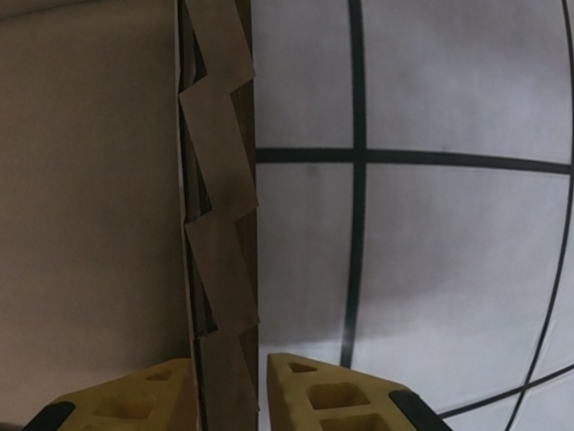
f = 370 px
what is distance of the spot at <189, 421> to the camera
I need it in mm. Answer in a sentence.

The camera sees the spot at <189, 421> at a depth of 75mm.

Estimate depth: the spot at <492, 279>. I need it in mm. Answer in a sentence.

In camera coordinates, the spot at <492, 279> has a depth of 119mm.

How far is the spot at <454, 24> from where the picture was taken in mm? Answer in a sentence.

From the viewpoint of this photo, the spot at <454, 24> is 98mm away.

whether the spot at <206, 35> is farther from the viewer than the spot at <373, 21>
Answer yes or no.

No.

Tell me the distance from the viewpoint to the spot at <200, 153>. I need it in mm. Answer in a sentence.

From the lens, the spot at <200, 153> is about 38mm away.

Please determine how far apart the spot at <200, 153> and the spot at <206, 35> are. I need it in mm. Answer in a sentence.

Measured in 3D, the distance from the spot at <200, 153> to the spot at <206, 35> is 13mm.

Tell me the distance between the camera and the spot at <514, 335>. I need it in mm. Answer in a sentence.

The spot at <514, 335> is at a depth of 129mm.

